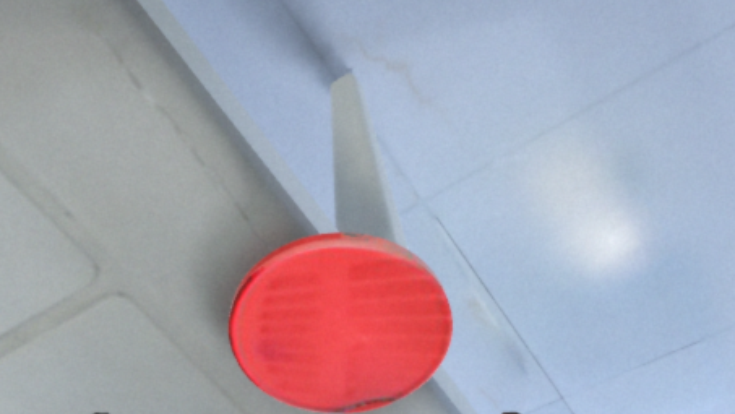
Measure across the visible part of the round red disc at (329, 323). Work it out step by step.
Real span ≈ 5.0 cm
Endpoints: (228, 323), (452, 323)
Span in pixels = 452 - 228 = 224 px
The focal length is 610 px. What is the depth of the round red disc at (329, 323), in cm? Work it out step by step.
Distance = focal length * real span / span in pixels = 610 * 5.0 / 224 = 13.6 cm
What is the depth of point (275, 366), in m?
0.142
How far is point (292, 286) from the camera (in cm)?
13.0
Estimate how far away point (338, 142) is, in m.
0.677
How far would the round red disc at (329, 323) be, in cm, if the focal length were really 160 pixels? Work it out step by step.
Distance = focal length * real span / span in pixels = 160 * 5.0 / 224 = 3.6 cm
